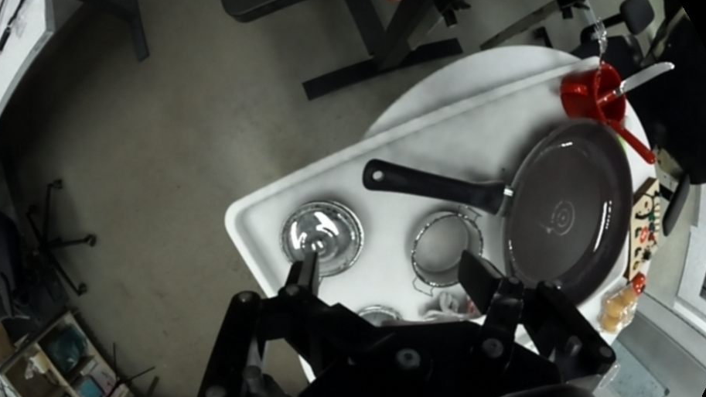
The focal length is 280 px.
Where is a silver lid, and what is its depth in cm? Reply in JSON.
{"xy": [305, 232], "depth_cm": 31.4}
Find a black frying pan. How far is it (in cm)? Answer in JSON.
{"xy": [565, 173], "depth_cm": 33.0}
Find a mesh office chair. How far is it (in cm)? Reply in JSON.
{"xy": [23, 272], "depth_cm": 67.0}
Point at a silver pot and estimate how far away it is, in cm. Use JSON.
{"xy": [429, 262], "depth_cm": 36.9}
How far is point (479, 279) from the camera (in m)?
0.130
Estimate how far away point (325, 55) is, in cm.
93.9
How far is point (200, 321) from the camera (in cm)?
126.4
